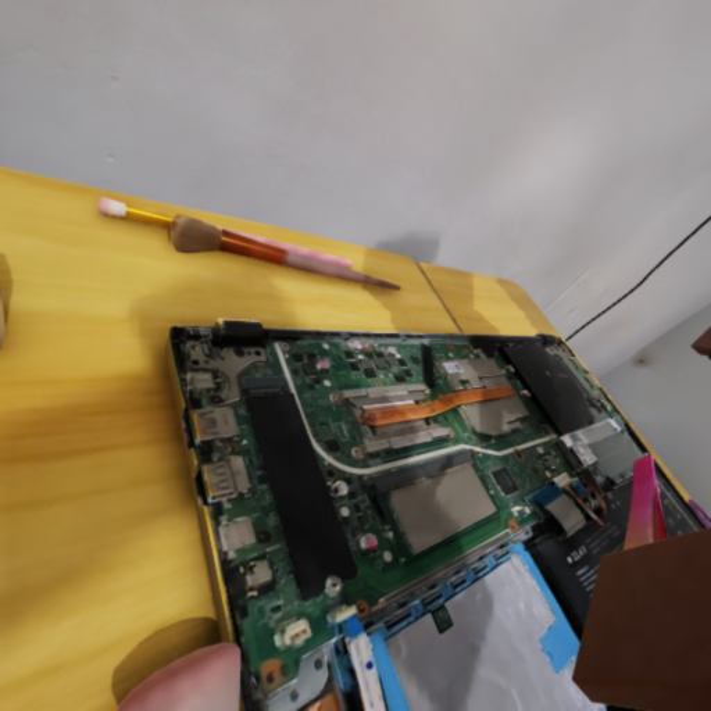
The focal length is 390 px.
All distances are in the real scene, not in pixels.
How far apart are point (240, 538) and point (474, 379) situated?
0.175m

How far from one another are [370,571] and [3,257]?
189 mm

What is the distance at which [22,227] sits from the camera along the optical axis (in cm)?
16.8

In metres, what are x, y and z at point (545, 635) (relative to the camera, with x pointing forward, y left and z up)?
(0.157, -0.077, -0.114)

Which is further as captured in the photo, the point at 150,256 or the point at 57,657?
the point at 150,256

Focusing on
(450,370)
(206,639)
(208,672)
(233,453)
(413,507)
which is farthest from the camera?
(450,370)

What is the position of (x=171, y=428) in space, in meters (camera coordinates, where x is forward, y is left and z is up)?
(0.148, 0.071, -0.028)

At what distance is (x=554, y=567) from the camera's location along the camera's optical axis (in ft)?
0.607

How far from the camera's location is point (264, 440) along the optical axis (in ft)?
0.491

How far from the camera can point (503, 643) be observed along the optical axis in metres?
0.145

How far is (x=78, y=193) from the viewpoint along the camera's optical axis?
19.6cm

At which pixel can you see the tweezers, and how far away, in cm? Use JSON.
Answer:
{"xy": [645, 490], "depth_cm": 10.9}

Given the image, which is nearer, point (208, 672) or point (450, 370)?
point (208, 672)

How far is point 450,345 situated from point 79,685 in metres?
0.236

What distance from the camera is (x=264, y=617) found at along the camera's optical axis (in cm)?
11.5

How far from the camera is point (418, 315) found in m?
0.296

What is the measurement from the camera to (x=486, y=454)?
0.215 meters

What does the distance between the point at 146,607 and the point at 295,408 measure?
82mm
